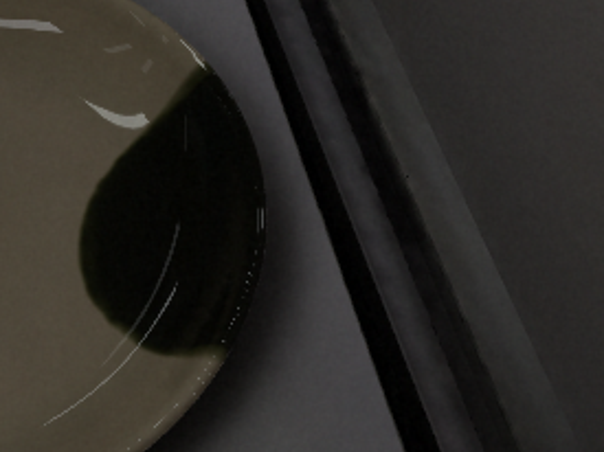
In this image, the depth of the surface at (438, 36) is roughly 34.4 centimetres.
The beige plate at (14, 156) is at a depth of 27.9 centimetres.
When the surface at (479, 104) and the surface at (326, 9) are compared by distance to the camera, the closer is the surface at (479, 104).
Comparing how far the surface at (407, 115) and the surface at (233, 446) are from the camera, the nearer is the surface at (233, 446).
The actual distance between the surface at (233, 446) and the beige plate at (14, 156) is close to 8.3 centimetres.
The range from the camera to the surface at (594, 31) is 26.7 centimetres.
